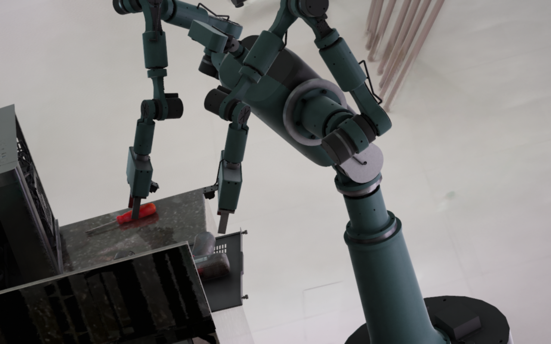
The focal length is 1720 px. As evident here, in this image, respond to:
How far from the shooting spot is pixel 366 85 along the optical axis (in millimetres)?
3990

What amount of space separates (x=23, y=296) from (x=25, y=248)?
250mm

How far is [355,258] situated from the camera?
4.584 metres

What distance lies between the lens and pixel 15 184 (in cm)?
405.0

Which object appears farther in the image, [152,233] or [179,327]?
[152,233]

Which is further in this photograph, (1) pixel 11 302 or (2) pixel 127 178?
(2) pixel 127 178

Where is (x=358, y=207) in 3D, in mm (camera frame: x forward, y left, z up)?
(4512, -218, -92)

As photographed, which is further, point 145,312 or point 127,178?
point 127,178

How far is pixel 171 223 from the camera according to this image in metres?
4.415

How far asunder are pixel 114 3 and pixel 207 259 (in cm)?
78.6

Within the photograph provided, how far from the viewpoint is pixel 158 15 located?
437.2 centimetres

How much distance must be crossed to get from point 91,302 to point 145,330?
0.142m

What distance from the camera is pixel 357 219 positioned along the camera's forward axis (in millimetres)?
4536

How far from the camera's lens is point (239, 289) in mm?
4034

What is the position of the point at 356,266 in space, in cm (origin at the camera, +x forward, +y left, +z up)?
(460.1, -21.7, -25.4)

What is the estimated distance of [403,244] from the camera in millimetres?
4594

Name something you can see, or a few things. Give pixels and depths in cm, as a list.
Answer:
- cordless drill (206, 269): 407.8 cm
- red screwdriver (125, 216): 447.6 cm

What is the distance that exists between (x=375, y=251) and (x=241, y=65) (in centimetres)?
65.0
